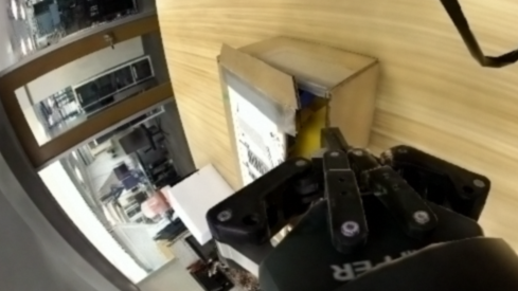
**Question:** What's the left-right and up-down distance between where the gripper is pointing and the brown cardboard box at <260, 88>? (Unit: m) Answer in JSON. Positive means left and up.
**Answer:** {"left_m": 0.050, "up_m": 0.024}

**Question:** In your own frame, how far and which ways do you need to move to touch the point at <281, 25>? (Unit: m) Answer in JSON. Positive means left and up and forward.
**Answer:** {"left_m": 0.028, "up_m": 0.079, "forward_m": 0.209}

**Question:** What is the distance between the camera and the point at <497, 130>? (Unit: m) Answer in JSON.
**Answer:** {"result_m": 0.201}

